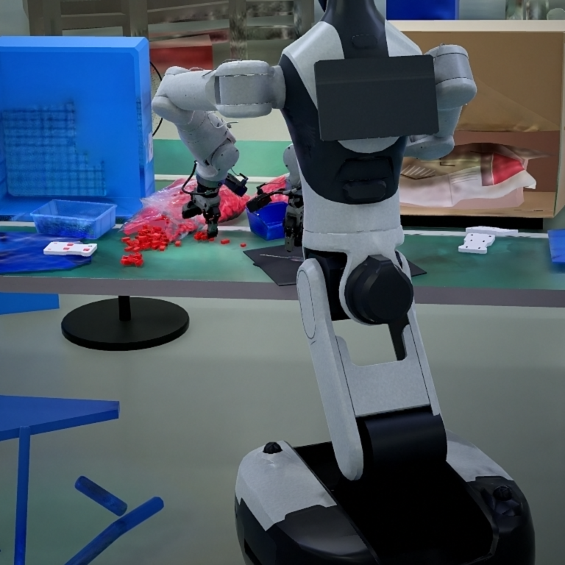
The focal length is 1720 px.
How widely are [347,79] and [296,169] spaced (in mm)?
501

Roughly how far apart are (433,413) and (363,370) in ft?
0.61

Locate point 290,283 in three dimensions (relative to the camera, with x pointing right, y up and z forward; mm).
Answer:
(19, -3, 4141)

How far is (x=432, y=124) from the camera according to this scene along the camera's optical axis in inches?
147.39

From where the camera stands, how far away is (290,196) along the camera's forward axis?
4201 mm

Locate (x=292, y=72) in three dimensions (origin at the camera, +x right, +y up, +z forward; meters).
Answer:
(0.022, 0.458, 3.763)

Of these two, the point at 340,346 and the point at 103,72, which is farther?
the point at 103,72

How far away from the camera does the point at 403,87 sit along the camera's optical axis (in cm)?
372.4

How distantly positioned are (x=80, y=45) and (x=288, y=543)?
1502 millimetres

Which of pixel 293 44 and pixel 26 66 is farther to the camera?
pixel 26 66

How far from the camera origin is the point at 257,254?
14.260 ft

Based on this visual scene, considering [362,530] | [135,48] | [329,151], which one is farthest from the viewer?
[135,48]

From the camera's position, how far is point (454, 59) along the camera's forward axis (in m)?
3.91

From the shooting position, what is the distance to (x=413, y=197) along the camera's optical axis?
4593 mm

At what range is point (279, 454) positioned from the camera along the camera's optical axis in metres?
4.07

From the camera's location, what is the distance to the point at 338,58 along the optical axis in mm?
3737

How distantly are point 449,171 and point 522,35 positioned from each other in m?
0.47

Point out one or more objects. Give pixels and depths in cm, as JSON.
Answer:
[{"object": "small blue bin", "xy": [92, 224], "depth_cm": 448.2}, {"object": "blue stool", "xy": [51, 417], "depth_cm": 417.9}]
